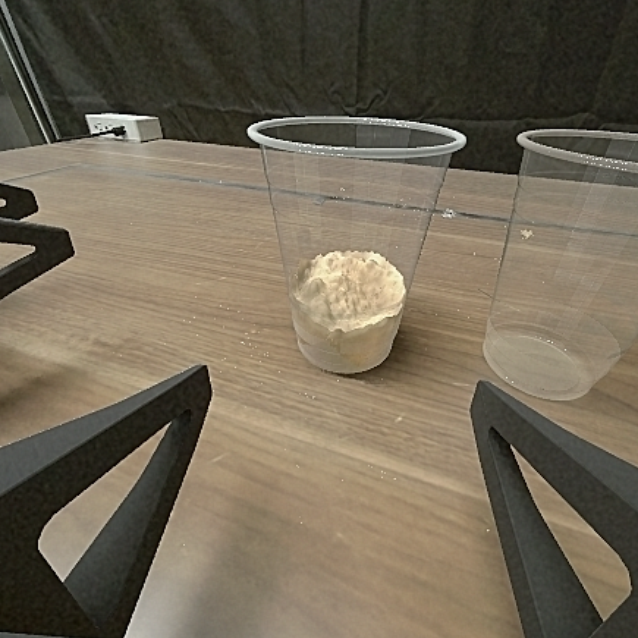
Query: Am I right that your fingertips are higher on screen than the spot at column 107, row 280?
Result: no
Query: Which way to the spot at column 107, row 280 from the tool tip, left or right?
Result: left
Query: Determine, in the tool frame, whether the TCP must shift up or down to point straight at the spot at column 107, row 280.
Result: down
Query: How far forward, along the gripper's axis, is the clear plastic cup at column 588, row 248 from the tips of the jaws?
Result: around 1.7 inches
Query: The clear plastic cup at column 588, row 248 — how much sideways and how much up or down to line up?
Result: 3.8 inches to the right, then 1.4 inches up
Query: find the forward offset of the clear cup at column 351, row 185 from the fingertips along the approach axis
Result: around 1.6 inches
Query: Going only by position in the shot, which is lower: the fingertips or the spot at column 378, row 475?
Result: the spot at column 378, row 475
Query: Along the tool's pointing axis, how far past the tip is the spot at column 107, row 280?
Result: around 6.0 inches
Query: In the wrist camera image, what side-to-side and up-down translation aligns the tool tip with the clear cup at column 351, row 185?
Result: 0.1 inches to the right, then 2.3 inches up
